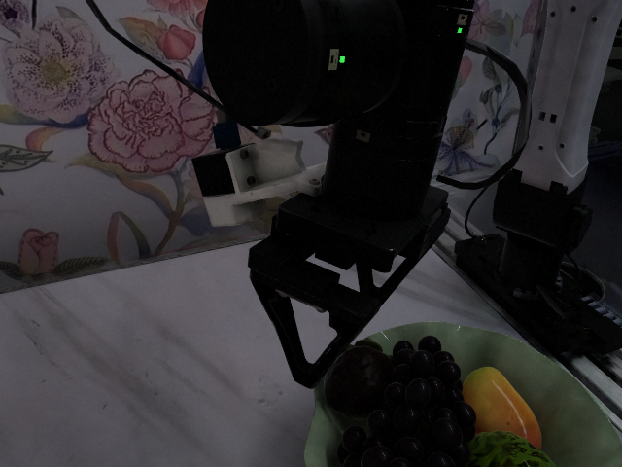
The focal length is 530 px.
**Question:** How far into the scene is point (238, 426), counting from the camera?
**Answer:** about 461 mm

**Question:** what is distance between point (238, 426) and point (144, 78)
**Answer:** about 422 mm

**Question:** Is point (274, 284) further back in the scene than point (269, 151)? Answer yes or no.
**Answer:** no

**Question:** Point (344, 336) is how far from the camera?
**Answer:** about 273 mm

